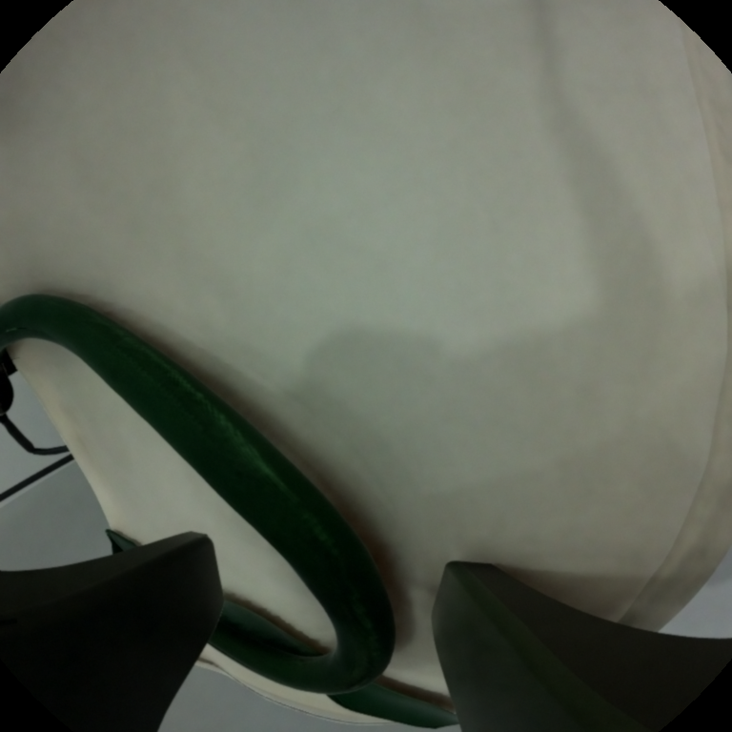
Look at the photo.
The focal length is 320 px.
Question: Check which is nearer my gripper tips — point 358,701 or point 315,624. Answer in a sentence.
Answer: Out of point 358,701 and point 315,624, the TCP is closer to point 315,624.

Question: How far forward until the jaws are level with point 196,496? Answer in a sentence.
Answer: Along the tool axis, point 196,496 sits beyond the tool tip by 25 millimeters.

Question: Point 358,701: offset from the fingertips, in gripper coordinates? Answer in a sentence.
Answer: Measured from the fingertips in the tool frame, point 358,701 lies 7 millimeters right, 80 millimeters down and 21 millimeters forward.

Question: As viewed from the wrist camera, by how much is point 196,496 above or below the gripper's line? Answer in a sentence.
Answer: Relative to where the jaws point in the wrist view, point 196,496 is 10 millimeters up.

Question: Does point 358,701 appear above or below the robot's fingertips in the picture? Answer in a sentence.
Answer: Point 358,701 appears below the robot's fingertips in the picture.

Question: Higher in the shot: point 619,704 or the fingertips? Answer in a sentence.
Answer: The fingertips are higher in the shot.

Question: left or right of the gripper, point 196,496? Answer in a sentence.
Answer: Compared with the jaws, point 196,496 is off to the left.

